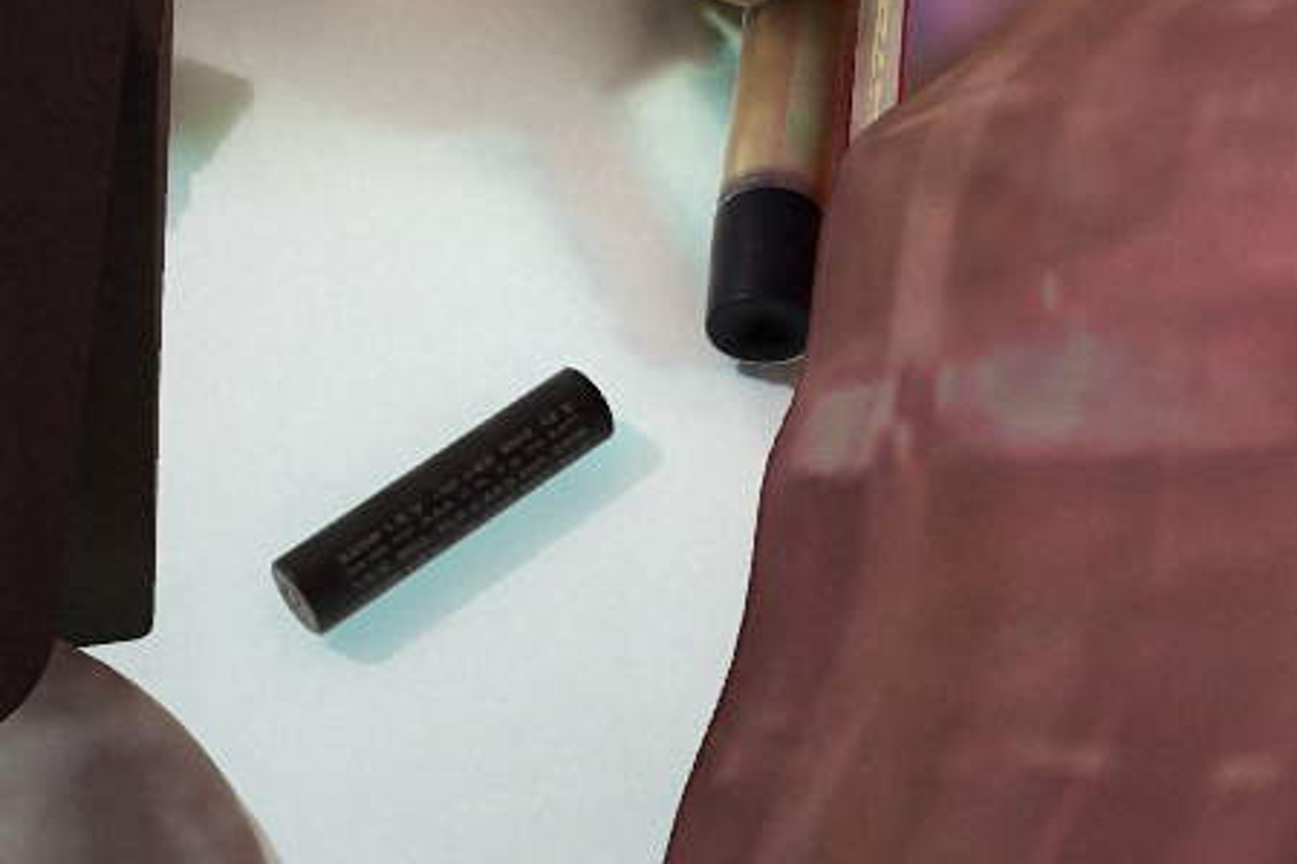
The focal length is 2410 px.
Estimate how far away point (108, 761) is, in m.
0.20
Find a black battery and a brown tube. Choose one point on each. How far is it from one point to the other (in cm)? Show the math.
Black battery: pixel (576, 426), depth ≈ 28.6 cm
Brown tube: pixel (764, 128), depth ≈ 30.8 cm
Offset across the image ≈ 4.3 cm
Depth offset = 30.8 - 28.6 = 2.2 cm
Total distance = √(offset across the image² + depth offset²) = √(4.3² + 2.2²) = 4.8 cm
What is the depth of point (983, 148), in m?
0.17
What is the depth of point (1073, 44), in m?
0.17
